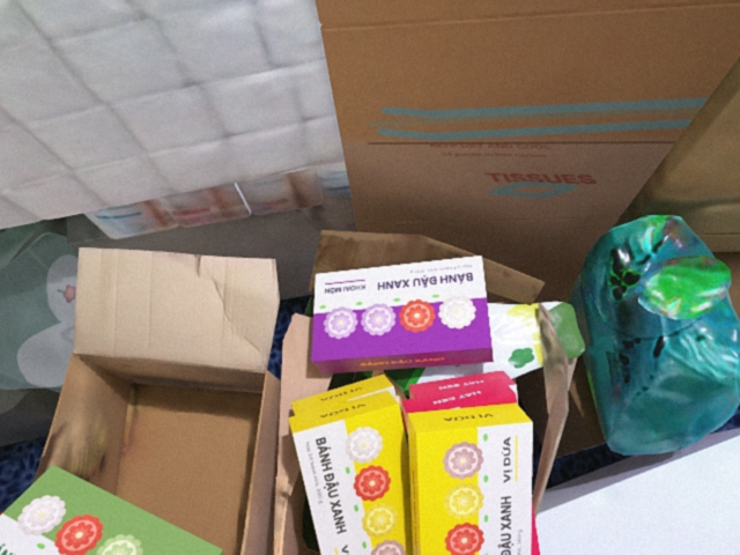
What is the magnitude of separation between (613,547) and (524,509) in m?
0.23

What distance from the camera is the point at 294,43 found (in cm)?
58.4

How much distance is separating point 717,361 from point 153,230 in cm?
84.4

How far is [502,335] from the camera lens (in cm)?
83.0

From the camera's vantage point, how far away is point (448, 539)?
27.21 inches

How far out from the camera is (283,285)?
1292 millimetres

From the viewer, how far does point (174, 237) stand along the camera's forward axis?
3.276ft

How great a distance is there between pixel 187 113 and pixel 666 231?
652mm

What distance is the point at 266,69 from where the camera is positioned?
0.61m

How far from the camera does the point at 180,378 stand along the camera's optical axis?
91.2 cm

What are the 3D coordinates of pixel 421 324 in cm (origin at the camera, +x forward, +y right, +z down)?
(76.8, 6.7, 6.1)

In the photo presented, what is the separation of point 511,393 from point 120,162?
55.7 centimetres

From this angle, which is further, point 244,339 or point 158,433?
point 158,433

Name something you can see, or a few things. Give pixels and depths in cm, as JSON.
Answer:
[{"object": "yellow product box", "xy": [490, 442], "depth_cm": 67.0}, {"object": "purple product box", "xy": [353, 301], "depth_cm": 80.6}]

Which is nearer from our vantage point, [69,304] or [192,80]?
[192,80]

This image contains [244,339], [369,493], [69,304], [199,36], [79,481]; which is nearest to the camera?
[199,36]

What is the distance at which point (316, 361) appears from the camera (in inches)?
30.51

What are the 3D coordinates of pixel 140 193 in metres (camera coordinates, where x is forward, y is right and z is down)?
(0.773, -0.308, -0.113)
